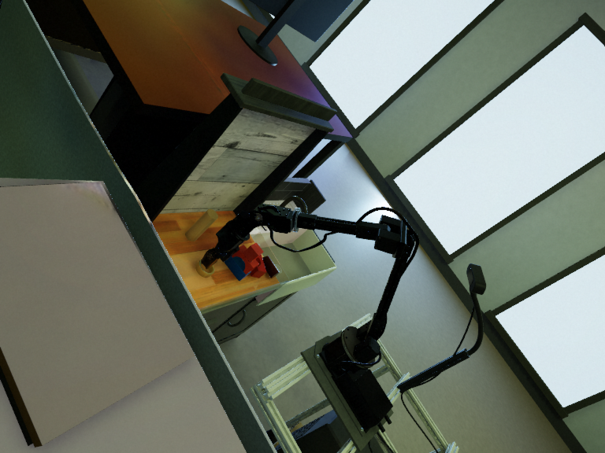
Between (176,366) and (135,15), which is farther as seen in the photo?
(135,15)

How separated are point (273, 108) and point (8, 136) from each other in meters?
0.571

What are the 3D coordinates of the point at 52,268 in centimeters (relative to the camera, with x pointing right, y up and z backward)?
(-29.7, -5.0, -51.6)

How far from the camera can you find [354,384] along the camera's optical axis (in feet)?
3.031

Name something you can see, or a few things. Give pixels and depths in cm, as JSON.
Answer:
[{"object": "beige cylinder", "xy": [200, 227], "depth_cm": 97.7}]

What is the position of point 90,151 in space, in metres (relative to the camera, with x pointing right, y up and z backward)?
(-0.365, 0.130, -0.749)

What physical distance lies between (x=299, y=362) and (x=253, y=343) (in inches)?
33.67

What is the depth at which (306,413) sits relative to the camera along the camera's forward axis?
4.547 feet

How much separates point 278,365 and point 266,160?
102.0cm

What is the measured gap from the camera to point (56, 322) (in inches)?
18.89

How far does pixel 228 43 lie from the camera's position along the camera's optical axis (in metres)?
1.490

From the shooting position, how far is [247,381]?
159.8cm

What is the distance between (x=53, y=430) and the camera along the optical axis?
41.5 cm

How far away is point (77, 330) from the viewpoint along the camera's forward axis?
19.35 inches

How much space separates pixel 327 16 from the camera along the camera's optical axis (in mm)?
1806

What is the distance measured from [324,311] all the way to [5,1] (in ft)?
5.902

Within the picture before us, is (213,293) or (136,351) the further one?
(213,293)

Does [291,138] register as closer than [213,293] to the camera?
No
